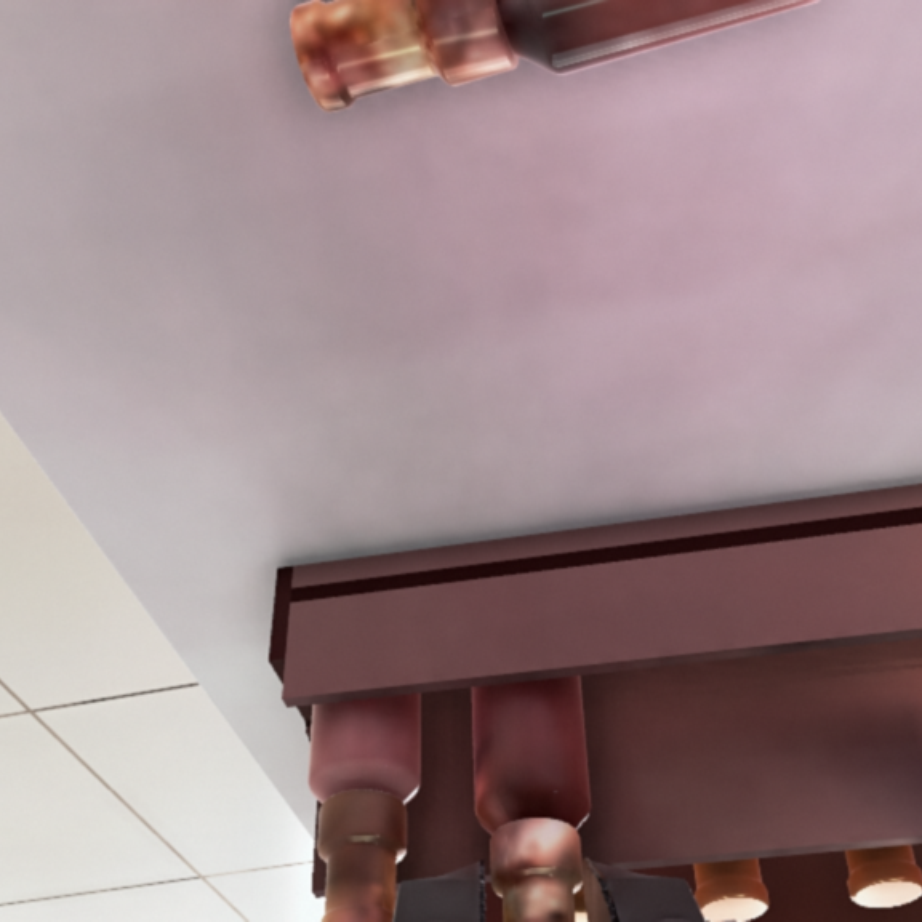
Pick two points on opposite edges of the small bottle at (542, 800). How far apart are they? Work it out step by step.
Physical size ~ 1.9 cm
Edge pixels: (475, 805), (590, 797)
Size in the image = sqrt((590 - 475)**2 + (805 - 797)**2) = 115 px
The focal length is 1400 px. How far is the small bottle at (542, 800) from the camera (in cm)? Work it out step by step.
Distance = focal length * physical size / size in the image = 1400 * 1.9 / 115 = 23.1 cm
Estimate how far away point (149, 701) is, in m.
1.787
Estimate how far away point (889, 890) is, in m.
0.234
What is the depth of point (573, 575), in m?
0.240
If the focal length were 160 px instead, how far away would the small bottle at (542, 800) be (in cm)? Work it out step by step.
Distance = focal length * physical size / size in the image = 160 * 1.9 / 115 = 2.6 cm
